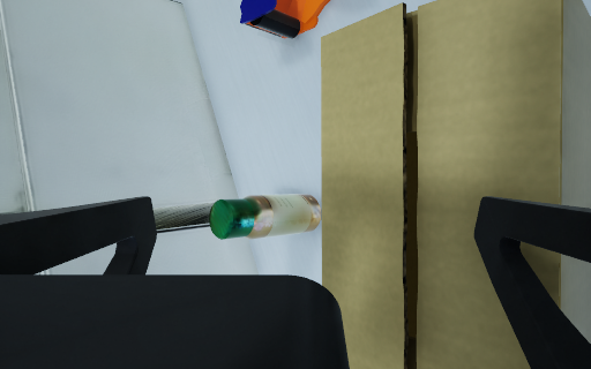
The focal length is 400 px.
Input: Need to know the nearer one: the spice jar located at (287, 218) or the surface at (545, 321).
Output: The surface at (545, 321)
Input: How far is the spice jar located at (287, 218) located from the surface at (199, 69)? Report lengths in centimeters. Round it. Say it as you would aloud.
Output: Twenty-seven centimetres
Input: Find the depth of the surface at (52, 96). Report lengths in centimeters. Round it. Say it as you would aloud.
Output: Thirty-six centimetres
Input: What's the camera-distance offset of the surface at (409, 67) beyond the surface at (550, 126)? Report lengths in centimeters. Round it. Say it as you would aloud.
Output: Four centimetres
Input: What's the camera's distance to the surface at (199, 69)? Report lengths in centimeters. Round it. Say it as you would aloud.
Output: Fifty centimetres
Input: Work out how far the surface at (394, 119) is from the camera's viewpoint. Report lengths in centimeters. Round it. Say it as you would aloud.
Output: Seventeen centimetres
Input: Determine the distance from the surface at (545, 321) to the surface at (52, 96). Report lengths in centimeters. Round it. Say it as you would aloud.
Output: Forty-one centimetres
